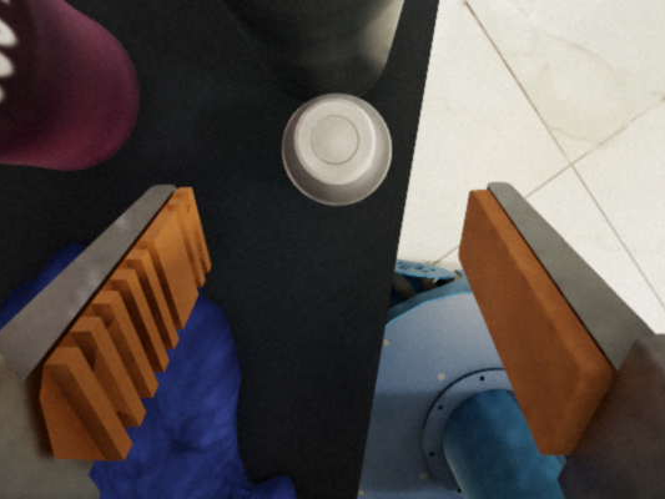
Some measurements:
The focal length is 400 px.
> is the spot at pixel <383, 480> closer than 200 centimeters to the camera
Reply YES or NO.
YES
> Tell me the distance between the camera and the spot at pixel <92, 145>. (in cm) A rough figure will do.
17
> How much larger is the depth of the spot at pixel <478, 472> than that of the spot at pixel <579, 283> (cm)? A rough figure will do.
50
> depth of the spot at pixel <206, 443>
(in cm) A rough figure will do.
18
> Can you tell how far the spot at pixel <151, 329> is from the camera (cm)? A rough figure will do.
5
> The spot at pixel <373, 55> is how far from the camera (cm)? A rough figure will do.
13
